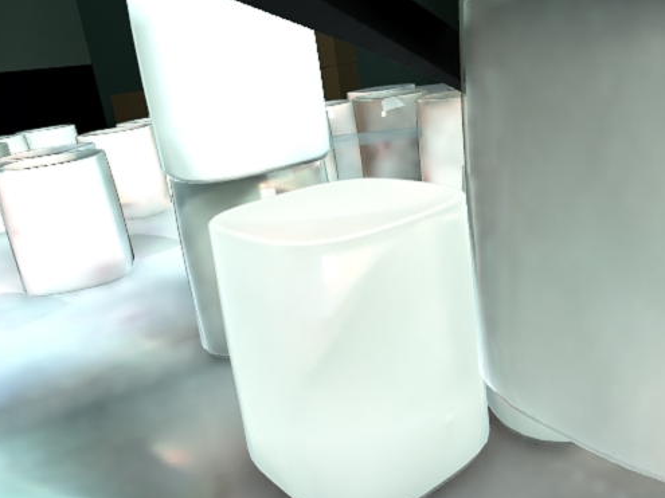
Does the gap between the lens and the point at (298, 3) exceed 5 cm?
yes

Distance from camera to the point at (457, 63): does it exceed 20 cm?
no

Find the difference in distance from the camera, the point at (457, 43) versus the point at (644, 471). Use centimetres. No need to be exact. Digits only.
2

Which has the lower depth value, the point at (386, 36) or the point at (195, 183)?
point at (386, 36)

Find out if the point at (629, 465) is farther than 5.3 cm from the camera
yes

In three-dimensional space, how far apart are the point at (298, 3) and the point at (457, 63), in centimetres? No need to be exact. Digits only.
4

